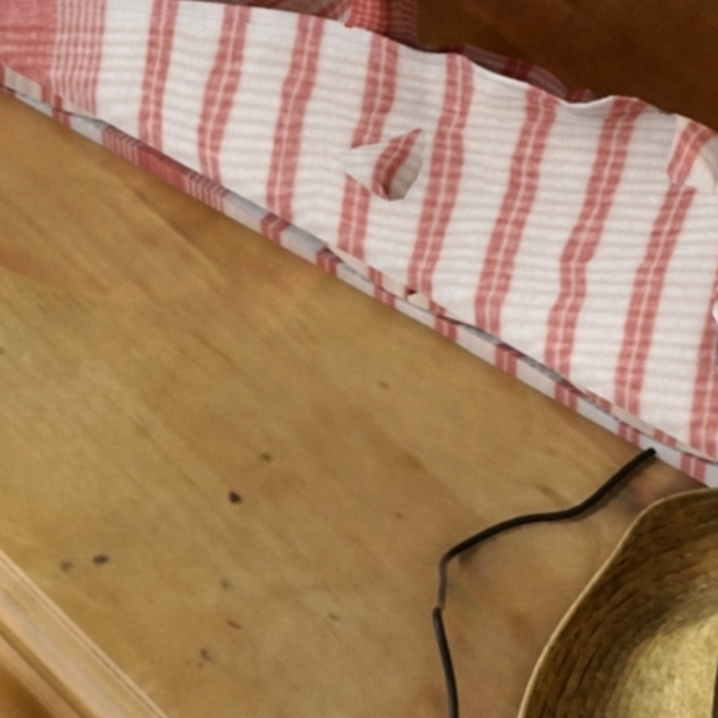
Q1. i need the depth for pixel <19, 706>
a) 44.3 in
b) 21.6 in
A1. a) 44.3 in

Q2. Give the depth of pixel <229, 152> relative to the camera.
a) 67.1 in
b) 44.3 in
A2. b) 44.3 in

Q3. what is distance between pixel <229, 152> and pixel <253, 159>
A3. 0.4 in.

Q4. Let me know the depth of pixel <126, 109>.
a) 45.0 in
b) 8.7 in
c) 15.1 in
d) 26.0 in
A4. a) 45.0 in

